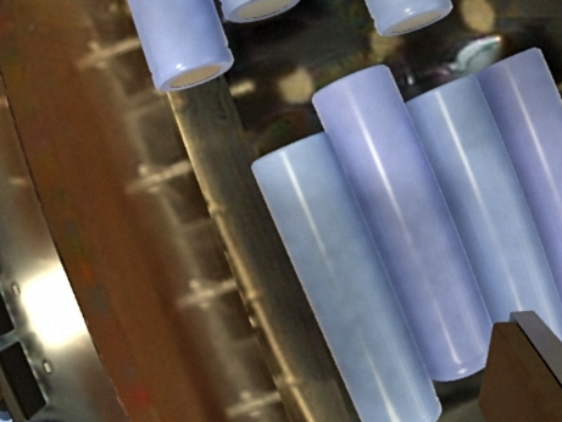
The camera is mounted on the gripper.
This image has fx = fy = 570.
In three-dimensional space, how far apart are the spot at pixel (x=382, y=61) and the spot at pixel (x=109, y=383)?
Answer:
Around 4.0 in, point to point.
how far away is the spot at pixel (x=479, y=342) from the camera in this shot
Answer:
Roughly 4.6 in.
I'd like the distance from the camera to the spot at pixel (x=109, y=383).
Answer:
Approximately 5.1 in.
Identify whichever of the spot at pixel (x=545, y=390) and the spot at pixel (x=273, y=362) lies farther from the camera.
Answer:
The more distant is the spot at pixel (x=273, y=362).
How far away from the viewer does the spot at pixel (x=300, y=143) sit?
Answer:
The camera is 4.5 in from the spot at pixel (x=300, y=143).
